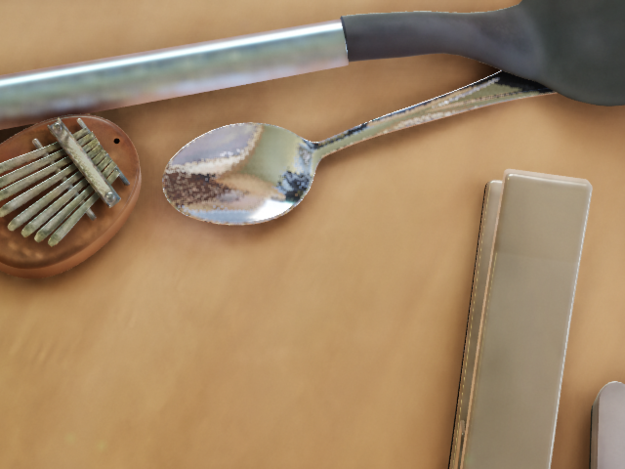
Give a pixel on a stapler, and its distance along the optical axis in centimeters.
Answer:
(519, 264), 83.1 centimeters

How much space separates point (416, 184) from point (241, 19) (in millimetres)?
97

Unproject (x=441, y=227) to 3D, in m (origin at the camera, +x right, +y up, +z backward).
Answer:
(0.050, 0.003, -0.889)

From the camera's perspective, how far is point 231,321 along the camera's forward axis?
875mm

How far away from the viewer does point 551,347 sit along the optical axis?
32.55 inches

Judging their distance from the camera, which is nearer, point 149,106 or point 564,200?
point 564,200

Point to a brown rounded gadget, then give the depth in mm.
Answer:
(93, 162), 868 mm

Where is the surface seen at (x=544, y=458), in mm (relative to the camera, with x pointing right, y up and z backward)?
(83, -80, -821)

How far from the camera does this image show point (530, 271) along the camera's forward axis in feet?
2.72

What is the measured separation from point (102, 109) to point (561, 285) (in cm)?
19.1

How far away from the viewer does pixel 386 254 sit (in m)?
0.89

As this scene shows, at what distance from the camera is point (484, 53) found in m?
0.89

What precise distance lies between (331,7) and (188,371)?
15.9 cm

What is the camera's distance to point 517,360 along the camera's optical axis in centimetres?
82.6

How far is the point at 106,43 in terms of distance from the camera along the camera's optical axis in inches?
35.74

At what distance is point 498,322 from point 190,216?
0.414 feet

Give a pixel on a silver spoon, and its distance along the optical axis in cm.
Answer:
[270, 159], 89.3 cm

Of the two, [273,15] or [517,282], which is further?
[273,15]

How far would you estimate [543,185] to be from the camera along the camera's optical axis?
0.83 meters
